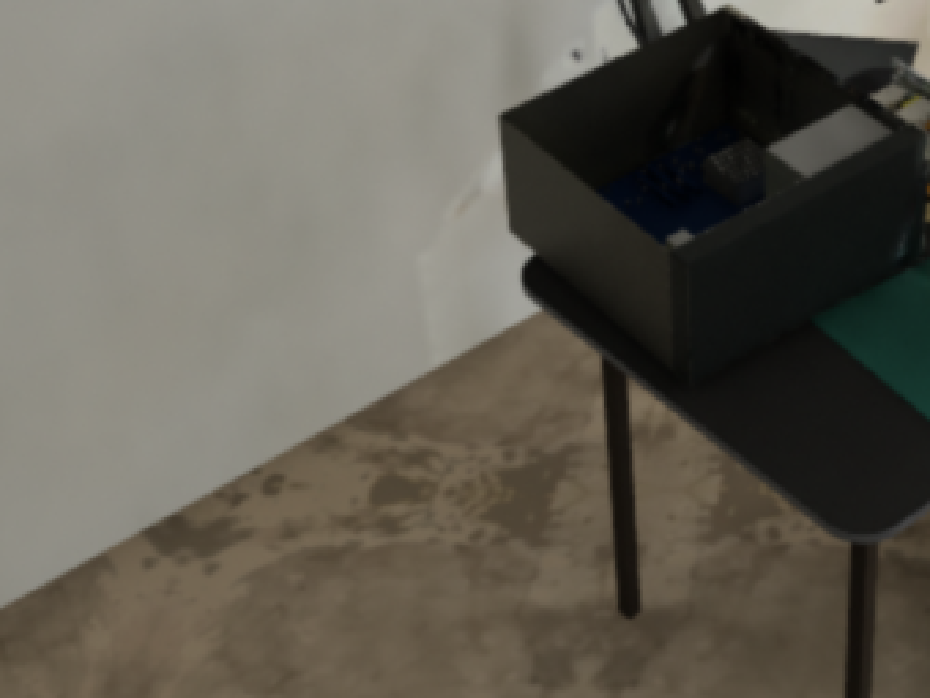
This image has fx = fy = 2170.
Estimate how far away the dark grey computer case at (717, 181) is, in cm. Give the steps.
Real size ≈ 47.7 cm
Opposite edges: (558, 271), (869, 97)
Size in pixels = √((869 − 558)² + (271 − 97)²) = 356 px
Distance = focal length × real size ÷ size in pixels = 2170 × 47.7 ÷ 356 = 290.8 cm
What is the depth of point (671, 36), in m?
3.055
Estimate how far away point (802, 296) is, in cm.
284.1
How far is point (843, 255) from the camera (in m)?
2.844
